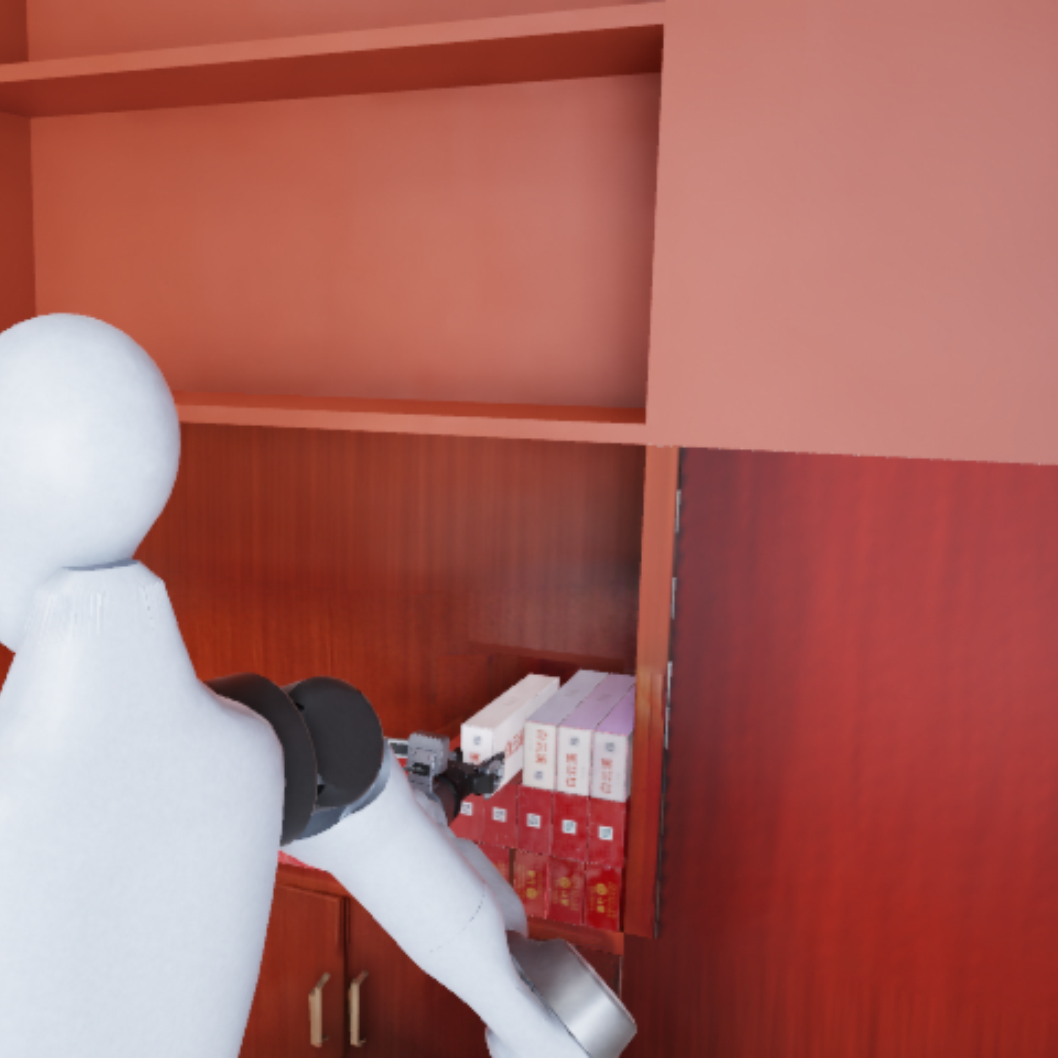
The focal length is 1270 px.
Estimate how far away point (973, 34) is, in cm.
137.3
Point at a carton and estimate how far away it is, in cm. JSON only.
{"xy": [607, 772], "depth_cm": 165.8}
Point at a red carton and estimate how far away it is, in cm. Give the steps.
Position in the image: (613, 821)
Opposite edges: (606, 865), (609, 800)
Size in the image = sqrt((609 - 606)^2 + (865 - 800)^2) = 65 px
True size ≈ 9.0 cm
Depth = focal length * true size / size in the image = 1270 * 9.0 / 65 = 175.8 cm
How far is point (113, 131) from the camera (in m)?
2.20
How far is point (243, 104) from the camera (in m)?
2.09
